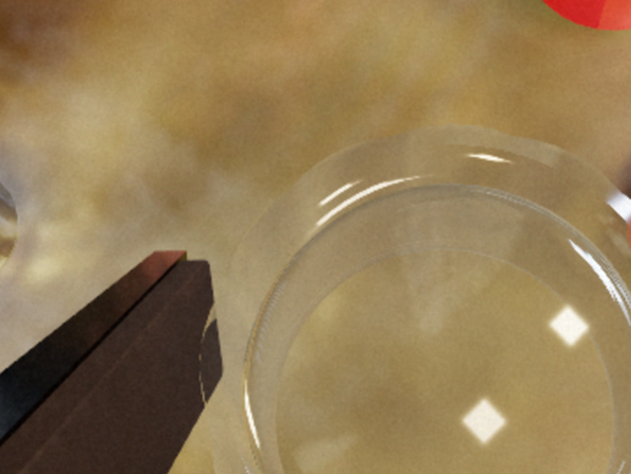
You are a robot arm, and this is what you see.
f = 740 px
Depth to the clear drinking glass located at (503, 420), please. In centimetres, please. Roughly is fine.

7 centimetres

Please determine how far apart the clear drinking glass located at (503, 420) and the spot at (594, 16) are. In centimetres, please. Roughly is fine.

22 centimetres

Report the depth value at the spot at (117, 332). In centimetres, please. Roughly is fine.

7 centimetres

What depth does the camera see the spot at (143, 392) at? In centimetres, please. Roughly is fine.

7 centimetres

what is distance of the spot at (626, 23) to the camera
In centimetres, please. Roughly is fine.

25 centimetres

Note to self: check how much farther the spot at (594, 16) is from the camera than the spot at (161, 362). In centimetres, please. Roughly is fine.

18 centimetres

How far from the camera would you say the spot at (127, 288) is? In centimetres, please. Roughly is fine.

8 centimetres

